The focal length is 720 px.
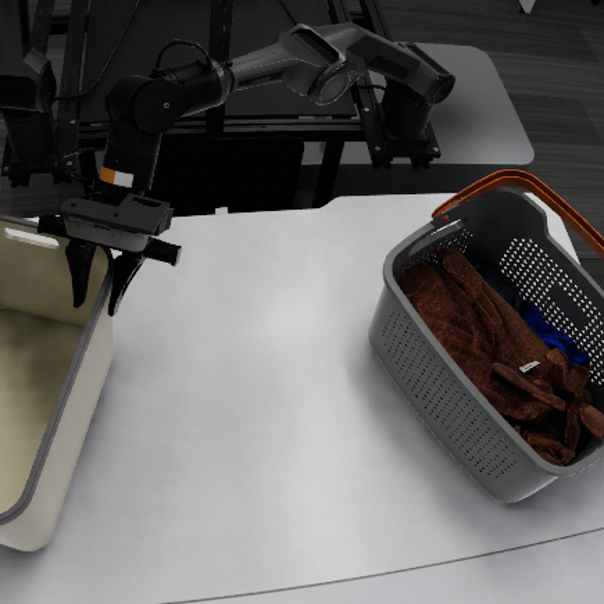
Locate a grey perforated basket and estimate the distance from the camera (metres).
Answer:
(485, 210), 0.980 metres

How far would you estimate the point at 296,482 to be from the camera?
2.958 feet

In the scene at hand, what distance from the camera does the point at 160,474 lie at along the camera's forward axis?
0.88m

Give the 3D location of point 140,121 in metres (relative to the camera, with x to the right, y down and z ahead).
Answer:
(-0.163, -0.185, 0.704)

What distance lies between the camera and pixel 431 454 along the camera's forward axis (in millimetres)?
946

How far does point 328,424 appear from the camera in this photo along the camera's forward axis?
950mm

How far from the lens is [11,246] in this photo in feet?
2.79

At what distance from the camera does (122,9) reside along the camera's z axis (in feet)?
4.46

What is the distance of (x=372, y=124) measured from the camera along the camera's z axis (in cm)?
121.3

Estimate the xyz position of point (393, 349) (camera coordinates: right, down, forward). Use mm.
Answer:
(122, 63, 950)

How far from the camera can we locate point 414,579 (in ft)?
2.79
